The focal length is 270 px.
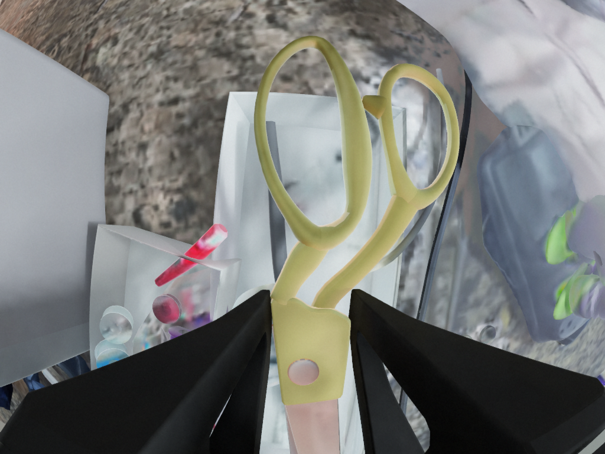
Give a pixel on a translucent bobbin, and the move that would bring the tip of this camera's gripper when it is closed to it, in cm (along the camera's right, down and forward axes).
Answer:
(115, 328), offset (-9.6, 2.4, 1.8)

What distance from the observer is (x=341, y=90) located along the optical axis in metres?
0.085

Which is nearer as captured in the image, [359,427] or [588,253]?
[588,253]

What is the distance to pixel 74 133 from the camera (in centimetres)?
10.4

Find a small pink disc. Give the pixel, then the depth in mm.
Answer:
(162, 310), 113 mm

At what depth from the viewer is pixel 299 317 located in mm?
84

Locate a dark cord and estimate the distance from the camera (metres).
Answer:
[464, 133], 0.125 metres

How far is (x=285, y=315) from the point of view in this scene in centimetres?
8.4

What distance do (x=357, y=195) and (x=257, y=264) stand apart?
0.238 ft

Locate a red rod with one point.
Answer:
(221,234)

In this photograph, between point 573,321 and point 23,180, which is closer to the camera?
point 23,180

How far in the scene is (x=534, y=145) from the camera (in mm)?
84

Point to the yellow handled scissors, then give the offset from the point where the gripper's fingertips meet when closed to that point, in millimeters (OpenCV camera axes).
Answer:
(314,411), offset (2, 43, -3)

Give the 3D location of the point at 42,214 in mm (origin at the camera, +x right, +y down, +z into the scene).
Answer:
(-117, -5, 84)

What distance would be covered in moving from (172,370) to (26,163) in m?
0.120

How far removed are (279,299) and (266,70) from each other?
7.7 centimetres

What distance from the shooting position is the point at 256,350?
7.3 cm

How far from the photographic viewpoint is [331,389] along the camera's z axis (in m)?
0.086

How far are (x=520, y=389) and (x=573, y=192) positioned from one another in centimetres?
11.7

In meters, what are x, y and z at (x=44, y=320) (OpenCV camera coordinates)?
(-0.114, 0.041, 0.077)

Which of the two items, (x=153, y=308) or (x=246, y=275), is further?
(x=246, y=275)

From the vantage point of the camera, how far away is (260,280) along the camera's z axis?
0.137m
